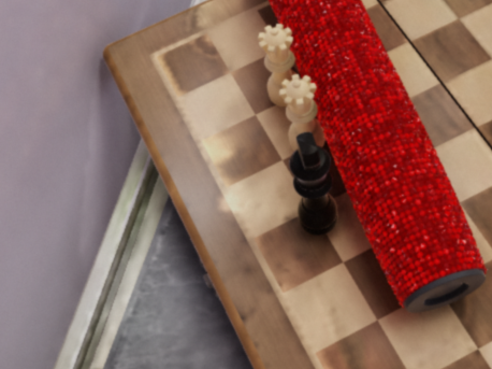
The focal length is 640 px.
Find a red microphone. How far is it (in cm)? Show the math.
Location: (356, 99)
Opposite edges: (319, 122), (402, 84)
Size in pixels = √((402 - 319)² + (122 - 84)²) = 91 px
Physical size ≈ 4.0 cm
Depth = focal length · physical size / size in pixels = 640 · 4.0 / 91 = 28.1 cm
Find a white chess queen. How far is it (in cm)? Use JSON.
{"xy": [283, 55], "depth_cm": 29.3}
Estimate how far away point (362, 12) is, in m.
0.296
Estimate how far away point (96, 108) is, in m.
0.360
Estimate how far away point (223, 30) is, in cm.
34.6
